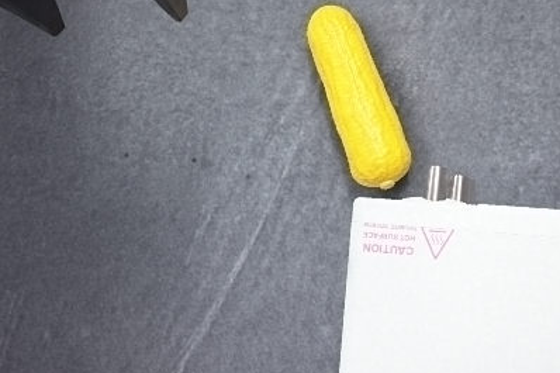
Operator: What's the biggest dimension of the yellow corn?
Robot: I'd guess 132 mm.
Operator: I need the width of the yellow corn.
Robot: Maybe 38 mm.
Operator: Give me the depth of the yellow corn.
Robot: Somewhere near 769 mm.
